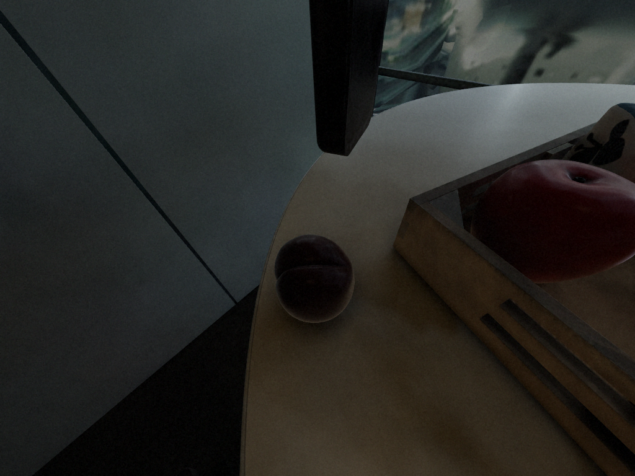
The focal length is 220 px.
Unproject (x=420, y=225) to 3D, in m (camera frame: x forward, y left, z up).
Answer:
(0.150, -0.071, 0.008)

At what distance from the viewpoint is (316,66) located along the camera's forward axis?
0.117 feet

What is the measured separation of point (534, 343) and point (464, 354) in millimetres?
38

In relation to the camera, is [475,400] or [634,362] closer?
[634,362]

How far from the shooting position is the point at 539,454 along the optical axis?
0.106 meters

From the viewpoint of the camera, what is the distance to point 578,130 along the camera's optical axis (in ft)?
0.652

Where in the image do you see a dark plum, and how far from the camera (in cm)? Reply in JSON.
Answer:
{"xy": [310, 274], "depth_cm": 11.9}

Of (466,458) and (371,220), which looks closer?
(466,458)

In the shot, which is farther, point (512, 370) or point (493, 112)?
point (493, 112)

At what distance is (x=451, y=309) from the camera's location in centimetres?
15.3

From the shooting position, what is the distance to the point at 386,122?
35.2 cm

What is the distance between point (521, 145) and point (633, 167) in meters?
0.177

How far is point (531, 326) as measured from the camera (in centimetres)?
11.1

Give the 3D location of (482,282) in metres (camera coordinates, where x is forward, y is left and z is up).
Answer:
(0.122, -0.093, -0.025)

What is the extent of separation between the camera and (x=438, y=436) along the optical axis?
0.112 metres

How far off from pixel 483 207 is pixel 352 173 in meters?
0.150

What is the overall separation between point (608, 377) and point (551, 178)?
95mm

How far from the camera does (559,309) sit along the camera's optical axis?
9.7 cm
